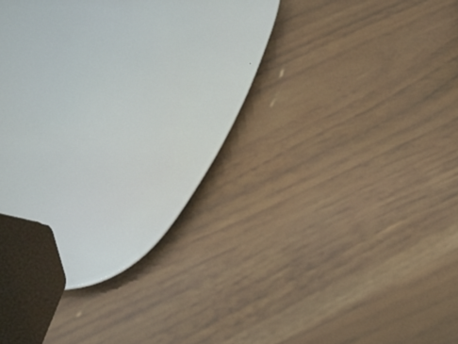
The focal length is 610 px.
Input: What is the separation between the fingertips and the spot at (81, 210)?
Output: ~0.176 m
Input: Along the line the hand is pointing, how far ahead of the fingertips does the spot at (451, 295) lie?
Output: ~0.119 m
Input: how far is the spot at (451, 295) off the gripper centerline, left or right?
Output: right by 0.071 m
